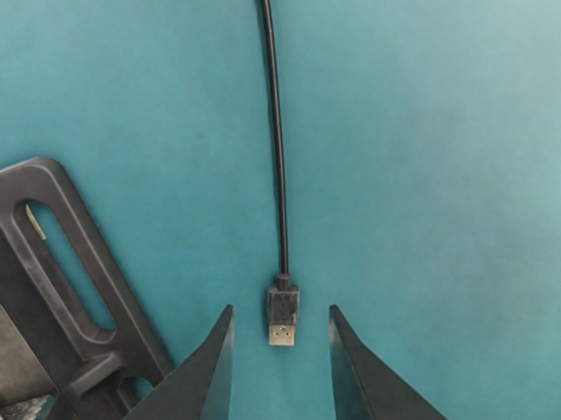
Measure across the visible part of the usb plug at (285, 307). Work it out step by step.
True size ≈ 1.4 cm
Opposite edges: (267, 307), (298, 308)
Size in the image = √((298 - 267)² + (308 - 307)²) = 31 px
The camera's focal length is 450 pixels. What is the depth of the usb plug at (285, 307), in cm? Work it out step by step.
Depth = focal length × true size / size in the image = 450 × 1.4 / 31 = 20.3 cm
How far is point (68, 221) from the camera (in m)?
0.18
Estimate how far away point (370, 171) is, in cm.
18.1
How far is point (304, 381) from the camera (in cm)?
22.3
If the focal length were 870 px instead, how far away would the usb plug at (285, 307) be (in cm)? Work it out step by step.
Depth = focal length × true size / size in the image = 870 × 1.4 / 31 = 39.3 cm
